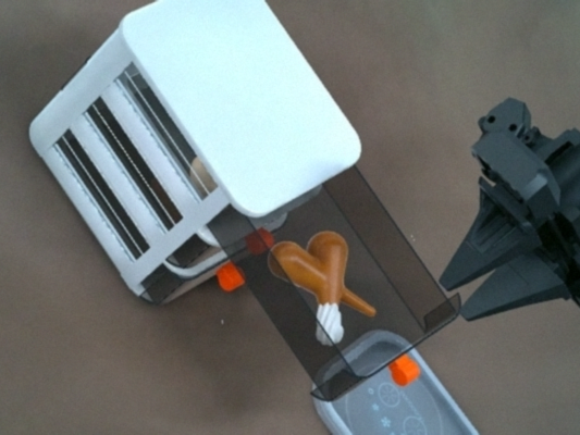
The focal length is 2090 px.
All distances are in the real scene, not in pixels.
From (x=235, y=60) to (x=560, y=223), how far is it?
26.0 cm

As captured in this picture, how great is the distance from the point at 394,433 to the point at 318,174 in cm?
24.6

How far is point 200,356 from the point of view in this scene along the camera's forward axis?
61.18 inches

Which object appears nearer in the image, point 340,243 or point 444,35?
point 340,243

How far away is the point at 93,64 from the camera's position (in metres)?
1.484

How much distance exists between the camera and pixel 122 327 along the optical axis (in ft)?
5.011

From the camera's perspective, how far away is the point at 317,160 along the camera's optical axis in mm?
1490

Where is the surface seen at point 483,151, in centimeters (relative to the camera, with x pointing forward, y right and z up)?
(141.4, 13.1, 4.4)

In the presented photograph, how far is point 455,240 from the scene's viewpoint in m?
1.750

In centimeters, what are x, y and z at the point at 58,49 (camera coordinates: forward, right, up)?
(161.3, -17.9, 13.0)

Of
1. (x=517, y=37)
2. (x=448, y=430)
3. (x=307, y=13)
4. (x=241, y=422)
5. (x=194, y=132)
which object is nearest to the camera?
(x=194, y=132)

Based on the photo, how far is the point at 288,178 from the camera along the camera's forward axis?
57.78 inches

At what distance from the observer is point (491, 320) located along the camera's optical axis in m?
1.730

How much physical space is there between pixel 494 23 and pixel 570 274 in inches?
16.72

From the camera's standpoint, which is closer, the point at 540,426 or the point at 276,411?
the point at 276,411

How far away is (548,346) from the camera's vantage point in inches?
69.00

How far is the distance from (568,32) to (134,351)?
2.062 feet
